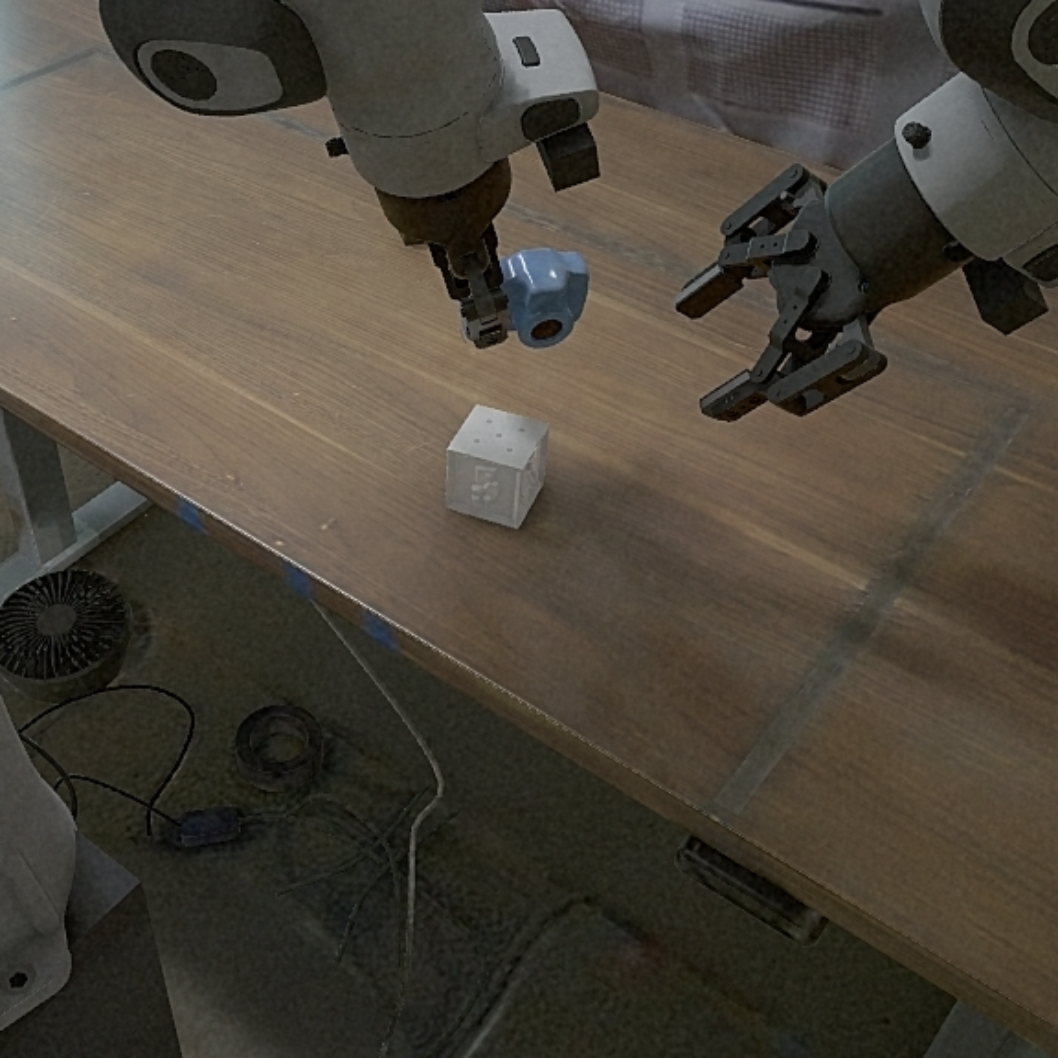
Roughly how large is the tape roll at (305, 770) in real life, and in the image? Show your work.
Actual span ≈ 12.6 cm
Edges: (279, 703), (279, 791)
Apparent span = 791 - 703 = 88 px
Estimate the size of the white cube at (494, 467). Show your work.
Actual span ≈ 7.3 cm
Edges: (481, 517), (509, 413)
Apparent span = √((509 - 481)² + (517 - 413)²) = 108 px
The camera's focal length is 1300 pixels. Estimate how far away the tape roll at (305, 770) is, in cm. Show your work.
Distance = focal length × actual span / apparent span = 1300 × 12.6 / 88 = 186.1 cm
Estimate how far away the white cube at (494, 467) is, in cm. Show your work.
Distance = focal length × actual span / apparent span = 1300 × 7.3 / 108 = 87.9 cm
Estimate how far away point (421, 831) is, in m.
1.724
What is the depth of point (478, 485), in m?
0.863
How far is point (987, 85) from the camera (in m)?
0.565
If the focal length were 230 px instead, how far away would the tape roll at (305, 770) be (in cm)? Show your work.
Distance = focal length × actual span / apparent span = 230 × 12.6 / 88 = 32.9 cm
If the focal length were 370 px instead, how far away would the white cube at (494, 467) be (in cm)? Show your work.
Distance = focal length × actual span / apparent span = 370 × 7.3 / 108 = 25.0 cm
